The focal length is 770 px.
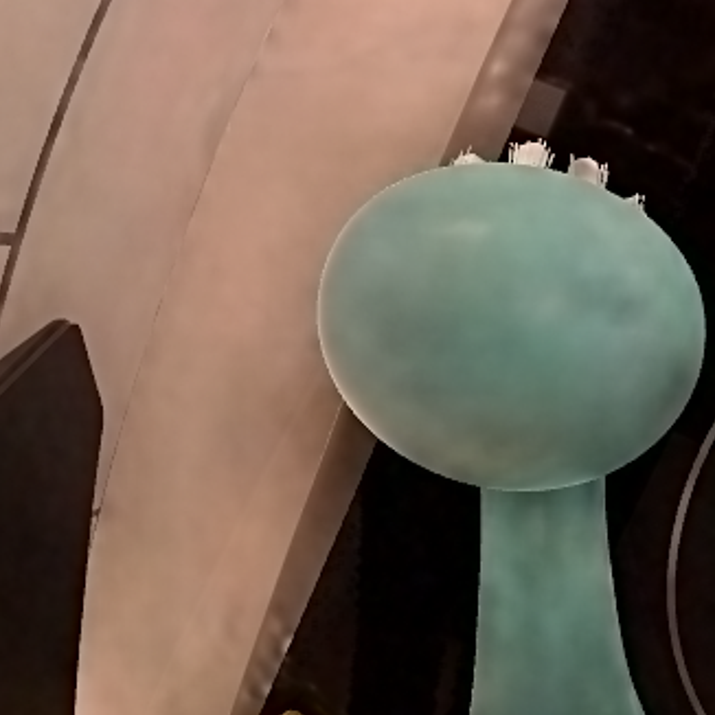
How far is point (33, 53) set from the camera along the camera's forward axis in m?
0.078

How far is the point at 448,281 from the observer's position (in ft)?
0.209

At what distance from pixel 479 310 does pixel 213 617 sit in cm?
8.8

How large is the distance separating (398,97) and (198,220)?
3.8 centimetres

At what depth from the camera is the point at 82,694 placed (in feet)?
0.470

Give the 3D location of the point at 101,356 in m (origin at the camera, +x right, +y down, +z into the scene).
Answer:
(-0.040, 0.000, 0.117)

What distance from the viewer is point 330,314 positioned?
0.074 meters

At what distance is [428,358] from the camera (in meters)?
0.068

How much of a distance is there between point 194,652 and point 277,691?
0.019 metres

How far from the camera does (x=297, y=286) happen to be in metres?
0.115

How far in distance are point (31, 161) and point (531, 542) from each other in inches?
2.88

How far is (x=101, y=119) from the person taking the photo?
93mm

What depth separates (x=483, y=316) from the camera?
64 millimetres

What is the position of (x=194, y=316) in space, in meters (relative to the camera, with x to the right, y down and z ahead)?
(-0.026, -0.006, 0.123)

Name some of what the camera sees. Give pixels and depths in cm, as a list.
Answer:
- turquoise brush (525, 395): 6.7 cm
